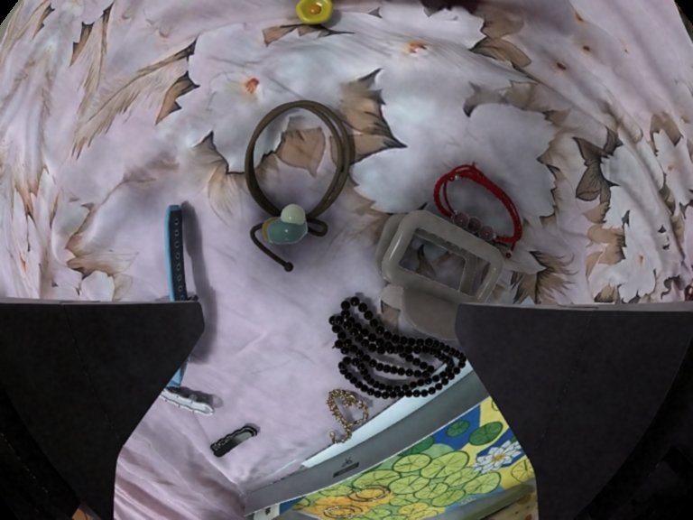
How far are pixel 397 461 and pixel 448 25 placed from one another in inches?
13.65

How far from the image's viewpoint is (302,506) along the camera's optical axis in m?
0.261

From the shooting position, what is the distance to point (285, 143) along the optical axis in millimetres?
136

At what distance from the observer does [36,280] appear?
0.142m

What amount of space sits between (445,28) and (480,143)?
0.071m

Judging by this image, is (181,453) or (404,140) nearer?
(404,140)

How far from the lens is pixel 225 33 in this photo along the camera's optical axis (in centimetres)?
10.6

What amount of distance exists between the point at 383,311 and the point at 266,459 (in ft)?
0.663

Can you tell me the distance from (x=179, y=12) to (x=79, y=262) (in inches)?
6.61

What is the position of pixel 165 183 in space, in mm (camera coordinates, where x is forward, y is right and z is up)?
(132, -99, 42)

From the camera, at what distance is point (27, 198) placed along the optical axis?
12.1 cm

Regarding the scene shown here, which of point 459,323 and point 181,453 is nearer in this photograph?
point 459,323

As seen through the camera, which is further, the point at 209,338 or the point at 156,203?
the point at 209,338

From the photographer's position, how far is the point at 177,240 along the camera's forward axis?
0.139m

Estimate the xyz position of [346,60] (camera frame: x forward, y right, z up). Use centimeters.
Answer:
(11.1, 0.0, 9.1)

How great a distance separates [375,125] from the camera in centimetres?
13.4

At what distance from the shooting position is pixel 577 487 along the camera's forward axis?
29mm
